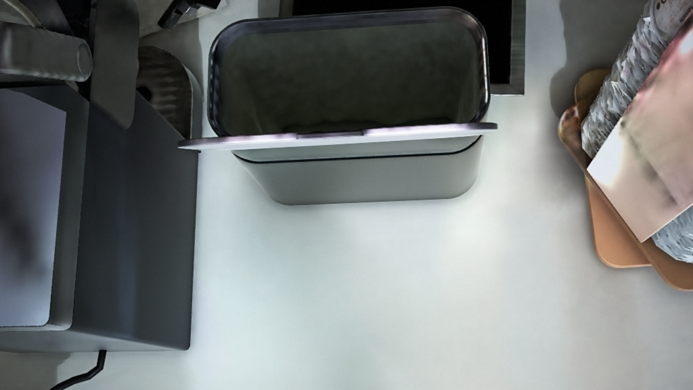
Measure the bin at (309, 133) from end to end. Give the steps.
Actual size ~ 24.4 cm
Opposite edges: (207, 115), (490, 100)
Size in pixels = sqrt((490 - 207)**2 + (115 - 100)**2) = 283 px
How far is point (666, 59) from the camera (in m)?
0.543
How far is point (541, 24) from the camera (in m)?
0.907
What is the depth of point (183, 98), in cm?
88.8
